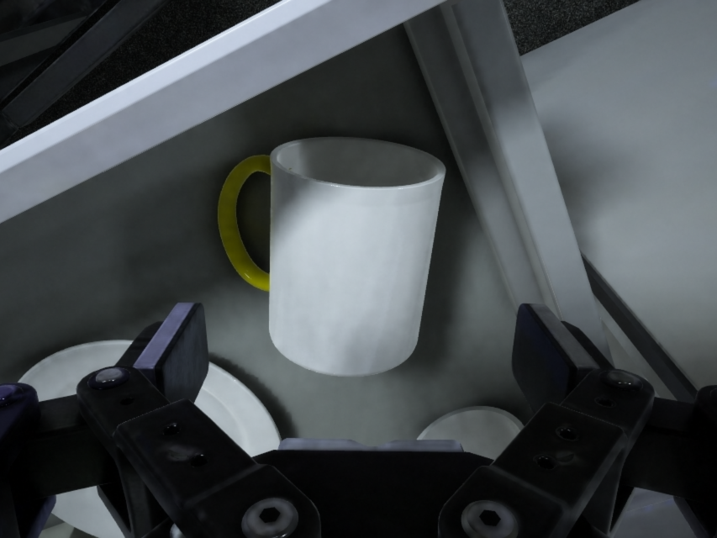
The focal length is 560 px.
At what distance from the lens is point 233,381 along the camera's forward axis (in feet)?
1.14

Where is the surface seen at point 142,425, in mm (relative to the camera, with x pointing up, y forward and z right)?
(-24, 85, -33)

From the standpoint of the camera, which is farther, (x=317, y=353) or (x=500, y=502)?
(x=317, y=353)

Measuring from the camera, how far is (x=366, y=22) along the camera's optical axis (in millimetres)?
145

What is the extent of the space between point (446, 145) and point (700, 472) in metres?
0.22

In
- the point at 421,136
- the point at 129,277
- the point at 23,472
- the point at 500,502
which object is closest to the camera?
the point at 500,502

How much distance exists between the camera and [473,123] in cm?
26.6

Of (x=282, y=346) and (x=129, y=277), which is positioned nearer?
(x=282, y=346)

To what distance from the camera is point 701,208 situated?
332mm

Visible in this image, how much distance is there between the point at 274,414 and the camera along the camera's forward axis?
386 mm

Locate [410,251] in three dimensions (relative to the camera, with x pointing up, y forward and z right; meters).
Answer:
(0.008, 0.250, 0.023)

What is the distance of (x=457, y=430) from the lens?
15.32 inches

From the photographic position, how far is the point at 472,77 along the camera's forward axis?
229 mm

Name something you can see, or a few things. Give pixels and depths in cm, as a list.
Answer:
- white mug (351,253): 24.0 cm

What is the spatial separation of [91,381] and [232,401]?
10.42 inches

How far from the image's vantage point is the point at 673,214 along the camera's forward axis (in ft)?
1.11

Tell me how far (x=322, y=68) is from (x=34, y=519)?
0.24 metres

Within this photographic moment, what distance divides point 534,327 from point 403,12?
87mm
